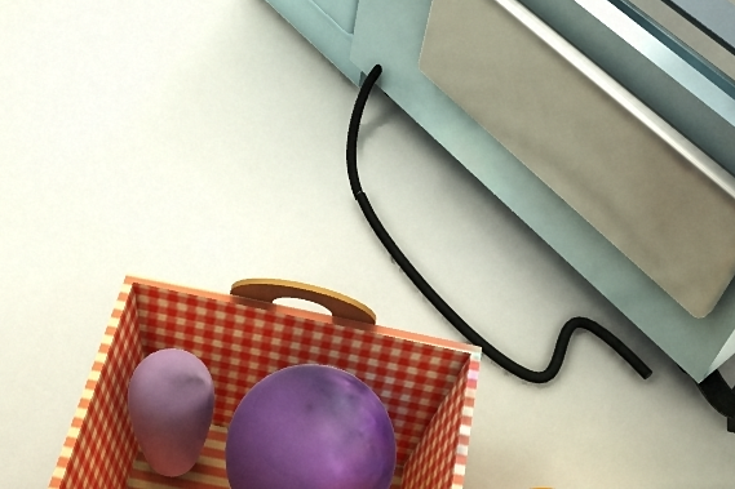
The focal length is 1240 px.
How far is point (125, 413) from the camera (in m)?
0.668
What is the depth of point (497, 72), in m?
0.716
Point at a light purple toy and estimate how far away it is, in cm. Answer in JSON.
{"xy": [167, 403], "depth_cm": 61.2}
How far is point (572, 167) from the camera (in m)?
0.699
